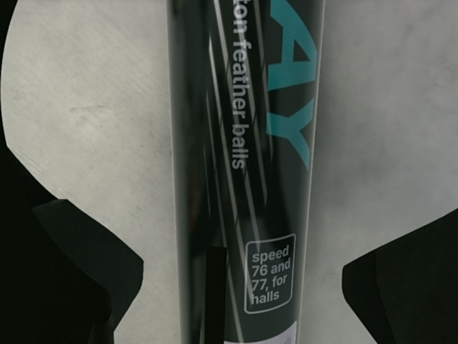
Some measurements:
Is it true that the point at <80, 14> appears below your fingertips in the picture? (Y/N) N
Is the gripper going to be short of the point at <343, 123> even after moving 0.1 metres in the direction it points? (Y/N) N
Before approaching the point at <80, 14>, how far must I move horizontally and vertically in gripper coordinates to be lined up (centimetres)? 9.2 centimetres left and 12.4 centimetres up
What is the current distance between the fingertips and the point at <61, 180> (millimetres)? 134 millimetres
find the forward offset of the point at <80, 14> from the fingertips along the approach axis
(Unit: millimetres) 57 millimetres
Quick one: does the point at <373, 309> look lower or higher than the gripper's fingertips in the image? lower
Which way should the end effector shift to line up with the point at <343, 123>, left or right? right
